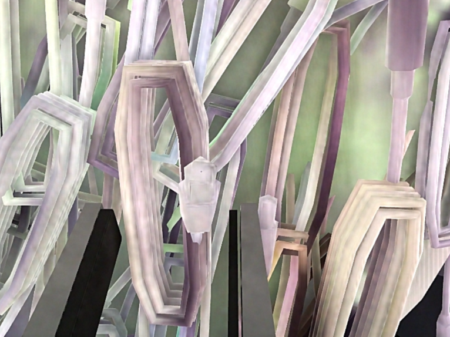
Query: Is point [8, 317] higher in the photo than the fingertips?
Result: No.
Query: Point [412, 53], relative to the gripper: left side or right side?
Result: Right.
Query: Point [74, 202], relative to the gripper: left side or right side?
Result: Left.
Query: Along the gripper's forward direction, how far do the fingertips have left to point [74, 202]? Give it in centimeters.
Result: 1.6 cm.
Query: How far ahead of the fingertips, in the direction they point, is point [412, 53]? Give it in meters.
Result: 0.009 m.
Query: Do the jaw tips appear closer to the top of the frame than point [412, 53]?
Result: No.
